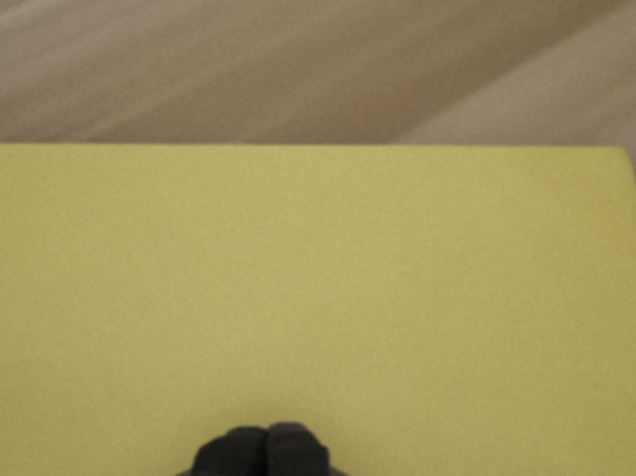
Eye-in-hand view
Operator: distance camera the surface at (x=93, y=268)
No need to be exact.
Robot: 0.14 metres
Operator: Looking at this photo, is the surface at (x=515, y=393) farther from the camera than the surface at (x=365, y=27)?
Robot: no
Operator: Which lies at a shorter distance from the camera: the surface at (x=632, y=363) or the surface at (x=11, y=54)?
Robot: the surface at (x=632, y=363)
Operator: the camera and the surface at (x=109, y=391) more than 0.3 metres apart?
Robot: no
